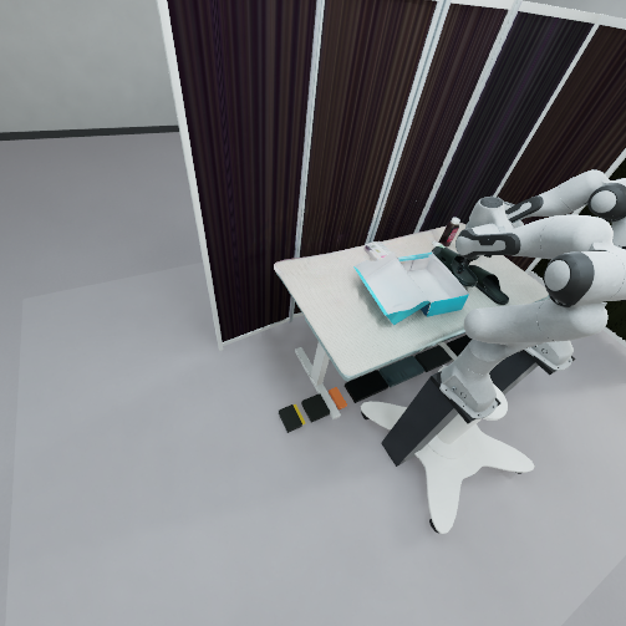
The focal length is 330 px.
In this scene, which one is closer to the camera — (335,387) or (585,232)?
(585,232)

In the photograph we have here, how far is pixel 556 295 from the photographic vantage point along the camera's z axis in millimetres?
716

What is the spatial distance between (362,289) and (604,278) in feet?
3.213

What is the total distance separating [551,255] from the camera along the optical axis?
808 mm

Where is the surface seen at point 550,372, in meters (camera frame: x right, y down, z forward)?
(1.011, 0.250, 1.349)

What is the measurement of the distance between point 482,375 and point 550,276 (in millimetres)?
512

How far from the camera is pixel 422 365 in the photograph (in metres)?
2.179

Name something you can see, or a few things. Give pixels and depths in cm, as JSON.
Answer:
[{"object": "open shoebox", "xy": [441, 294], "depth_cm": 161.8}, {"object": "flat black block", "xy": [356, 390], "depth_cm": 197.7}]

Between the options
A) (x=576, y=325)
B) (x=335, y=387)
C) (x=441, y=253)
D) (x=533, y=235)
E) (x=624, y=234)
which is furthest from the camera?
(x=335, y=387)

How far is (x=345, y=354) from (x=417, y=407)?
0.430m

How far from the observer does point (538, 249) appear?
32.82 inches

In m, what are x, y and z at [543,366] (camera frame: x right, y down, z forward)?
(0.995, 0.228, 1.370)

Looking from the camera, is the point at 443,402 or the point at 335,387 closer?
the point at 443,402

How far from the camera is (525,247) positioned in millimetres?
859

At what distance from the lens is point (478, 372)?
1.117 m

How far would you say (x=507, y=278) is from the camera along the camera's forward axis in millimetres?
1778

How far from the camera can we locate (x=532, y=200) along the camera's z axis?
4.065 feet

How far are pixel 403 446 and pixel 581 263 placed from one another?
1.216m
